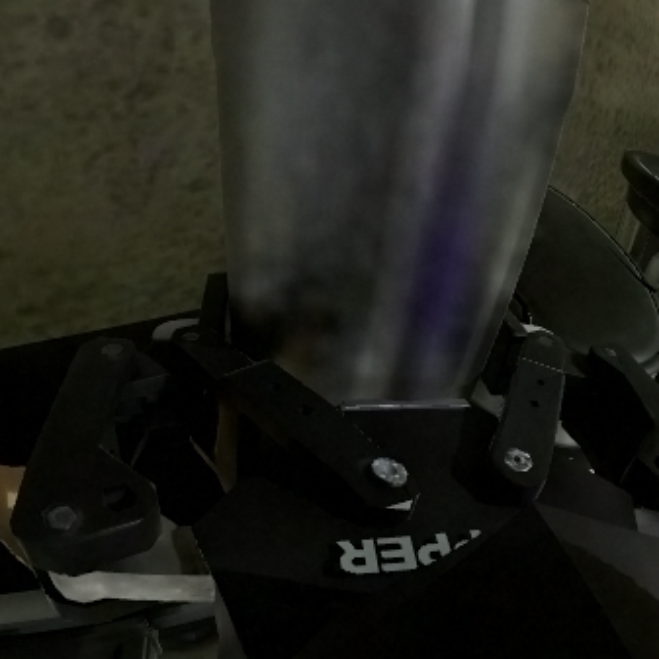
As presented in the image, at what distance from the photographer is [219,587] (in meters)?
0.06

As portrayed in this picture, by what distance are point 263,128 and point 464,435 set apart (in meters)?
0.07

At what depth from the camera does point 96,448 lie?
0.08 metres

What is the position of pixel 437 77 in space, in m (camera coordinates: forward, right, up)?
(0.066, 0.017, 0.037)

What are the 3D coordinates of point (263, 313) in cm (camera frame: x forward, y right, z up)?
(10.9, -1.5, 0.3)

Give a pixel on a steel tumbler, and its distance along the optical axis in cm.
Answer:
(378,278), 9.1 cm

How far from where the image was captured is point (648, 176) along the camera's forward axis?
30.5 centimetres

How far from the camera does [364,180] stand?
3.12 inches

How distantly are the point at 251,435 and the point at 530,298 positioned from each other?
17.1 centimetres

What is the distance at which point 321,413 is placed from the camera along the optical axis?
0.09 meters

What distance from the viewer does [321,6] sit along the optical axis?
6.2 centimetres

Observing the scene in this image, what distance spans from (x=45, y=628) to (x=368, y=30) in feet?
1.42

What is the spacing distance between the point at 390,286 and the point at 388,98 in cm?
3.5

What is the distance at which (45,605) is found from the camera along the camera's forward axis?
0.17 m

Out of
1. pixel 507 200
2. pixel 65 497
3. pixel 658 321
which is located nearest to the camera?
pixel 65 497

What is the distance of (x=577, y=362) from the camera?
0.419 feet

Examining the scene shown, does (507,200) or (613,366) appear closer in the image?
(507,200)

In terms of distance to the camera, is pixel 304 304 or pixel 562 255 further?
pixel 562 255
